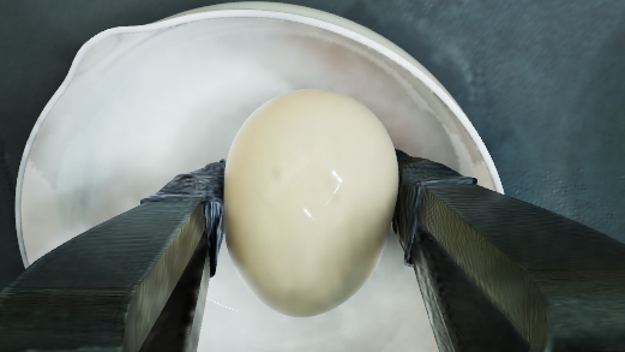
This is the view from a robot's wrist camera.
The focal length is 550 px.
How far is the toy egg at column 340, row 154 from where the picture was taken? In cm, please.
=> 11
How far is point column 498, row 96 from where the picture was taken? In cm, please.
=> 16
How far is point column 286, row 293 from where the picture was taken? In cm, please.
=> 12
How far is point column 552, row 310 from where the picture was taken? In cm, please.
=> 8
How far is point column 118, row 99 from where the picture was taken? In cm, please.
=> 14
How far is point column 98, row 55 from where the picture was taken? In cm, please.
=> 11
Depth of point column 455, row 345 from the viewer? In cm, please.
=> 11
